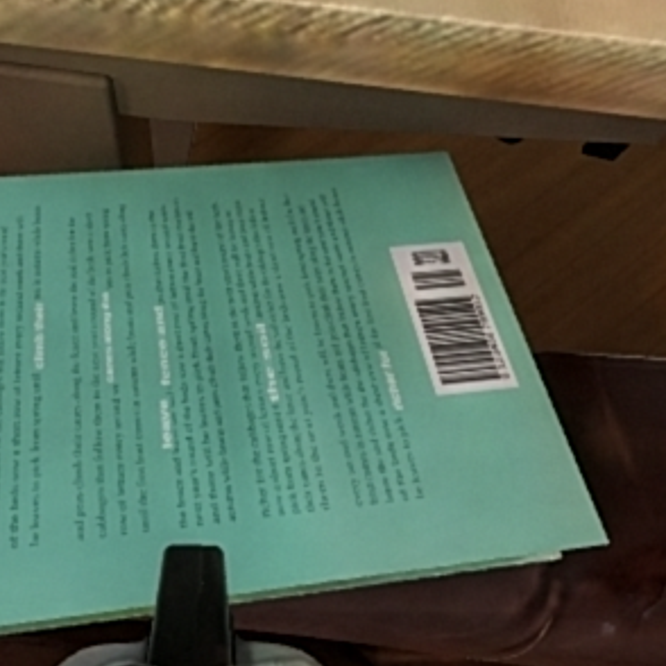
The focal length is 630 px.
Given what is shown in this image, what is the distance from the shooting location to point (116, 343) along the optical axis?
198mm

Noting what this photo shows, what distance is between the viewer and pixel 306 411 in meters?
0.202

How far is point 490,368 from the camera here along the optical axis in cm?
22.5

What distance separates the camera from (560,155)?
3.760 ft

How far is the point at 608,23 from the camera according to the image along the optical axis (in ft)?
0.685

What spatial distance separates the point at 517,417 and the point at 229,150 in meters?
0.898

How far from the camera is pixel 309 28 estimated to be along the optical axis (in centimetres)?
19.9

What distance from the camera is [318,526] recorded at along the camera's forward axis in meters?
0.185

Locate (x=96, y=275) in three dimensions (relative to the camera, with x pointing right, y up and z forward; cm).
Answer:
(-8.4, 2.0, 20.8)

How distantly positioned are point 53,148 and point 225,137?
78.6 cm

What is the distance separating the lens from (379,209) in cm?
25.0

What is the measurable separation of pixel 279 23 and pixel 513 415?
0.144 m

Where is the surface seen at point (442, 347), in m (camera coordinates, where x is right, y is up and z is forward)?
(0.033, -0.005, 0.225)

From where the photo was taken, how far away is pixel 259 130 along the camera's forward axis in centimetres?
104.4

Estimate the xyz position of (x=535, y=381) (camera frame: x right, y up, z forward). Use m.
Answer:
(0.063, -0.016, 0.226)
